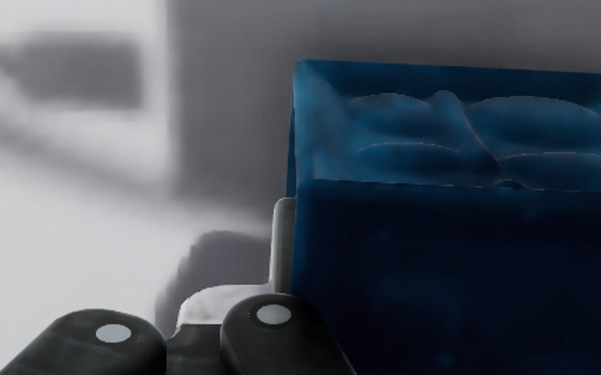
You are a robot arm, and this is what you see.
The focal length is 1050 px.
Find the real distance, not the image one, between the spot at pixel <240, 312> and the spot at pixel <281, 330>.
I'd say 6 mm.

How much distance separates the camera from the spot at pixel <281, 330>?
The spot at pixel <281, 330> sits about 119 mm away.

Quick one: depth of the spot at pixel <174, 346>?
I'd estimate 126 mm.

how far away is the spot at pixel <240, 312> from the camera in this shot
Close to 122 mm.

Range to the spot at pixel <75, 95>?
It's about 194 mm away.

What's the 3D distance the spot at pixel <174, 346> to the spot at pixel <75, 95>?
Roughly 81 mm.

